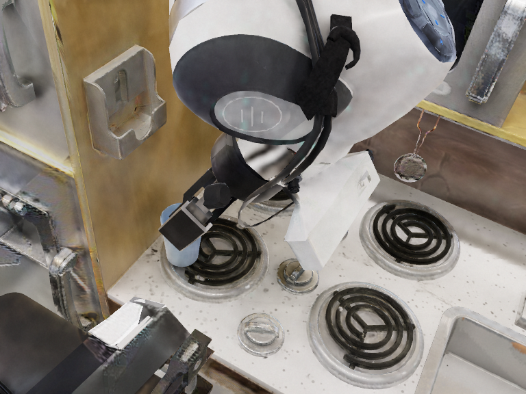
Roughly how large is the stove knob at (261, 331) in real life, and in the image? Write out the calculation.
True span ≈ 3.6 cm
Opposite edges: (250, 320), (272, 342)
Apparent span = √((272 - 250)² + (342 - 320)²) = 31 px
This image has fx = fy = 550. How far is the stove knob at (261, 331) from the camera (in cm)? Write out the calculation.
Depth = focal length × true span / apparent span = 550 × 3.6 / 31 = 63.9 cm
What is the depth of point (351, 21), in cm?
30.5
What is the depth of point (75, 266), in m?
0.65
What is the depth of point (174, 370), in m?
0.38
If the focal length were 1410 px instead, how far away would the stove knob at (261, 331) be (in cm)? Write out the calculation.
Depth = focal length × true span / apparent span = 1410 × 3.6 / 31 = 163.7 cm
